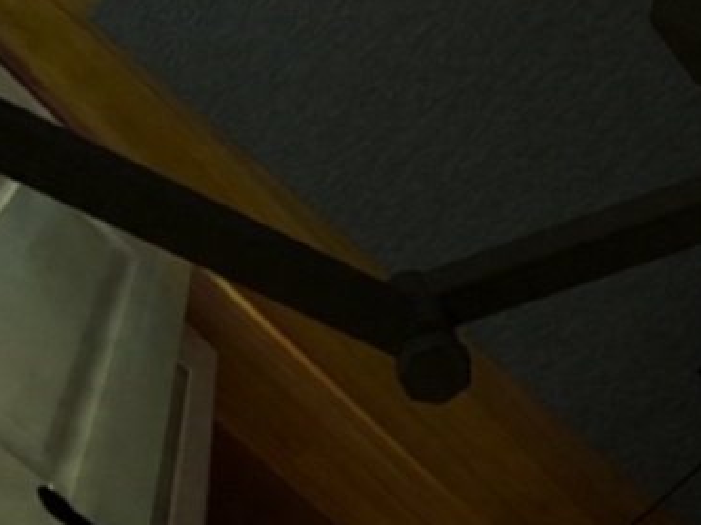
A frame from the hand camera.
[INFO] the surface at (x=332, y=259) camera range: 37.6 centimetres.
[INFO] distance from camera to the surface at (x=136, y=461): 97.3 centimetres.
[INFO] the surface at (x=210, y=440) camera distance: 142.7 centimetres.
[INFO] farthest of the surface at (x=174, y=198) and the surface at (x=27, y=290): The surface at (x=27, y=290).
[INFO] dist the surface at (x=27, y=290) to the surface at (x=210, y=440): 49.1 centimetres.
[INFO] the surface at (x=46, y=257) observed depth: 112.9 centimetres.
